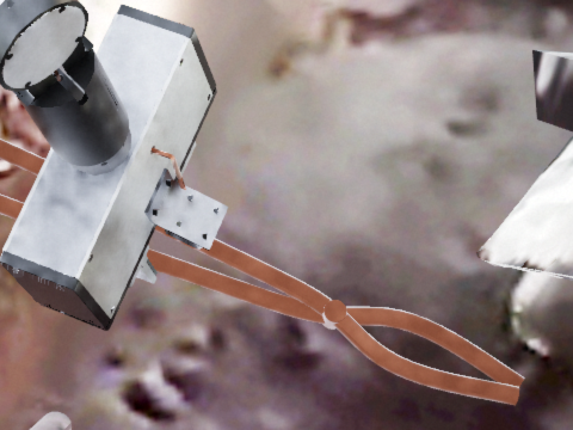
Which of the point at [146, 272] and the point at [112, 220] is the camera farther from?
point at [146, 272]

What's the spatial distance between the point at [96, 161] and the point at [383, 319] (mm)? Number only.
255

Which has the lower depth value, the point at [223, 276] or the point at [104, 94]?
point at [104, 94]

Which has more distance from the camera: the point at [383, 319] or the point at [24, 255]?
point at [383, 319]

What is the depth value of the point at [96, 161] (mm)? Number only.
838

What's the spatial distance between the point at [24, 255] and the point at [104, 94] (mm)? Number only.
107

